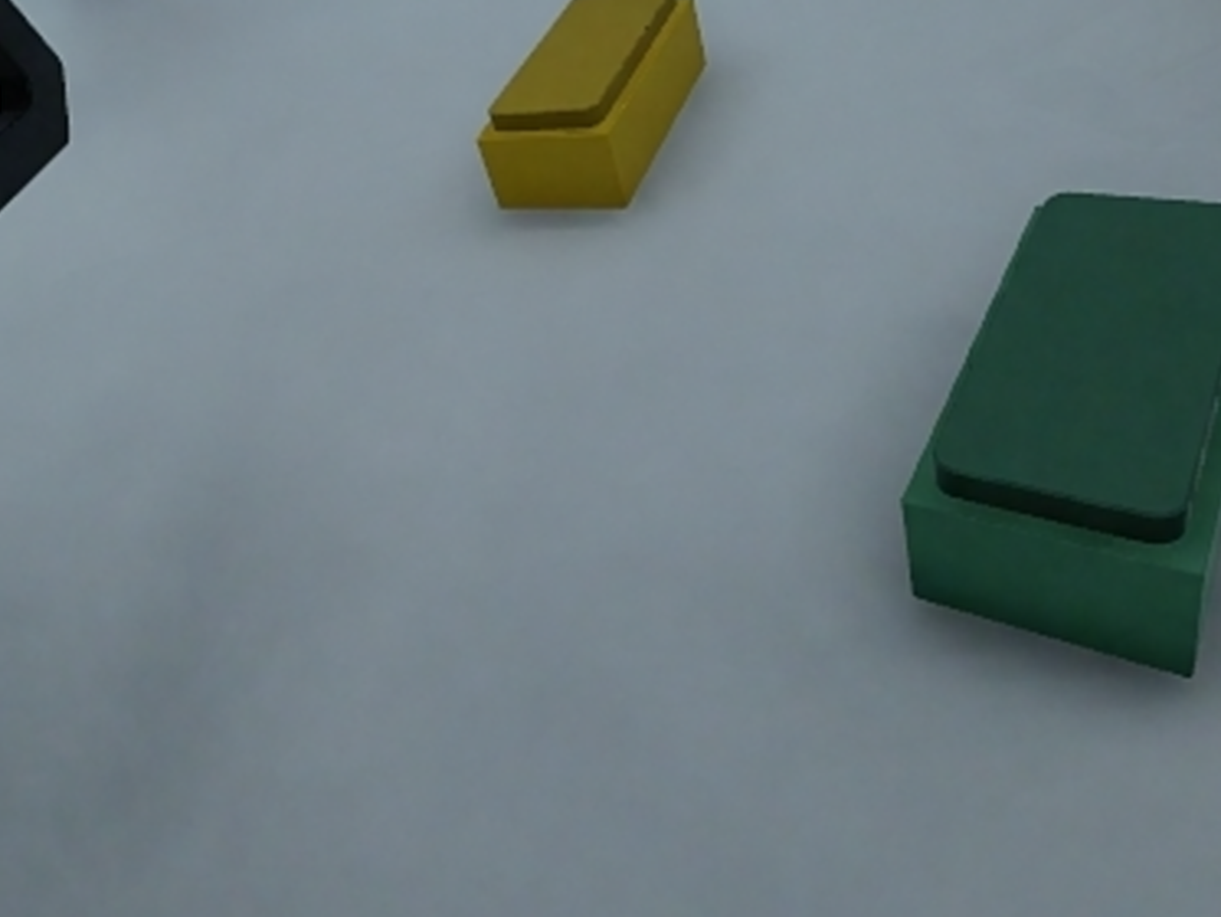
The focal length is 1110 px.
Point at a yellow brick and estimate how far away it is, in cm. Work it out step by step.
Location: (600, 126)
Edge pixels: (524, 60), (664, 138)
Apparent size = √((664 - 524)² + (138 - 60)²) = 160 px
Physical size ≈ 3.7 cm
Distance = focal length × physical size / apparent size = 1110 × 3.7 / 160 = 25.7 cm
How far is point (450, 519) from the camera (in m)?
0.18
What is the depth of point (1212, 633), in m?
0.13
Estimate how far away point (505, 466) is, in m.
0.19
